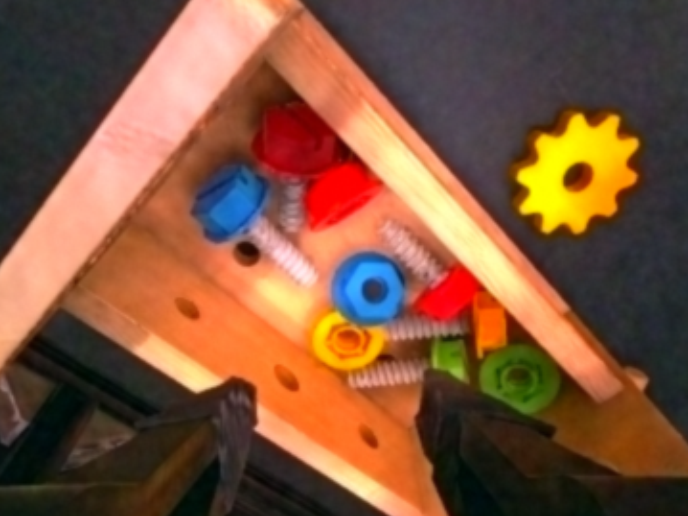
side-to-side offset of the blue-headed bolt @ (234, 200) from fingertips
Answer in cm. Format: JSON Use signs: + is left. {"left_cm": 3.8}
pointing line of jaws within 4 cm of the red bolt @ (292, 131)
Format: JSON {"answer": false}
In the approach direction, what's the distance between the fingertips and the red bolt @ (292, 131)? Answer in cm. Format: JSON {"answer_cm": 6.9}
